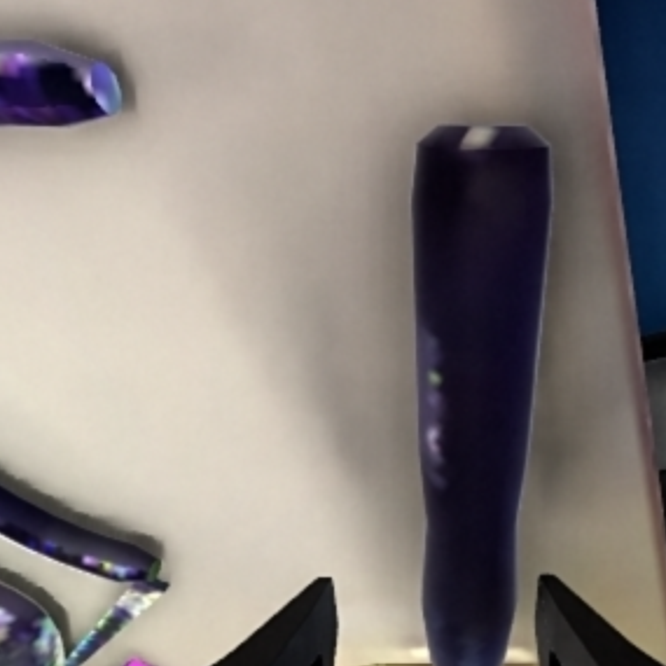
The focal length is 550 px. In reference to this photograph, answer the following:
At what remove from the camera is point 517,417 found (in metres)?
0.091

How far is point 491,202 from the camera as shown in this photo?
0.079 m

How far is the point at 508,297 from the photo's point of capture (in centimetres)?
8.3

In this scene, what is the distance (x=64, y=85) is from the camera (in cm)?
10.8

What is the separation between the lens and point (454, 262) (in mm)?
83

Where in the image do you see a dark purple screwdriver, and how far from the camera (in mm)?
(494, 223), 79 mm
